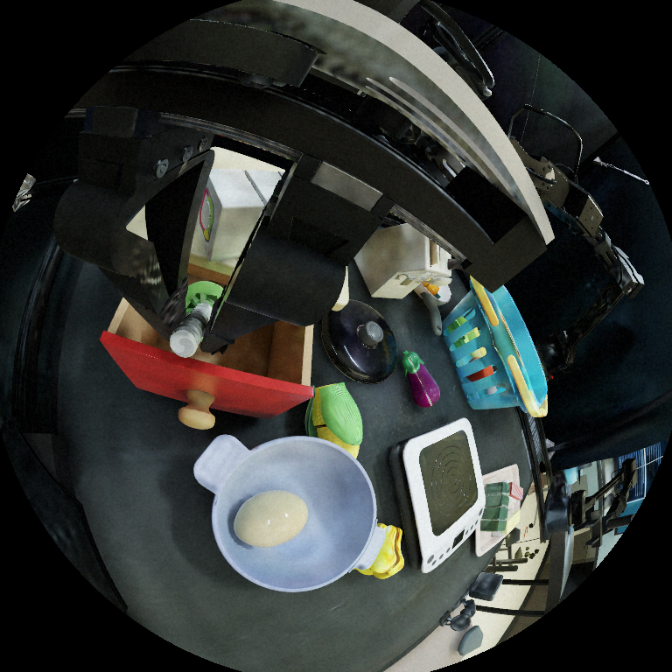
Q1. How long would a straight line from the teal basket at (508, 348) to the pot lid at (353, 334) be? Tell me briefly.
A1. Looks like 22.2 centimeters.

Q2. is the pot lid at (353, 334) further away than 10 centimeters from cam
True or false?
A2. true

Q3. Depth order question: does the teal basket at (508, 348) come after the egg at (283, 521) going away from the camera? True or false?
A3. true

